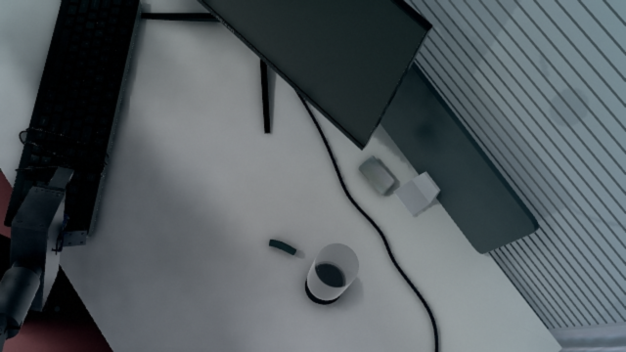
Question: Need the closer of the black computer monitor seen at (x=311, y=50) and the spot at (x=70, y=102) to the camera.
Answer: black computer monitor seen at (x=311, y=50)

Question: need distance the spot at (x=455, y=260) to the black computer monitor seen at (x=311, y=50)
Give it in cm. Just the number.
Answer: 44.7

Question: I want to know how far the grey rounded slab seen at (x=368, y=170) is from the camera. Give it in cm. Just the number.
Answer: 110.9

Question: Say whether the spot at (x=447, y=296) is located less than 80 centimeters from the camera that shot this.
Answer: nope

Question: What's the z-distance of the spot at (x=234, y=18) from the camera, in cm? Just the number.
Answer: 101.9

Question: Estimate the distance between the camera and the spot at (x=455, y=260). Give it in cm. Just the number.
Answer: 109.3

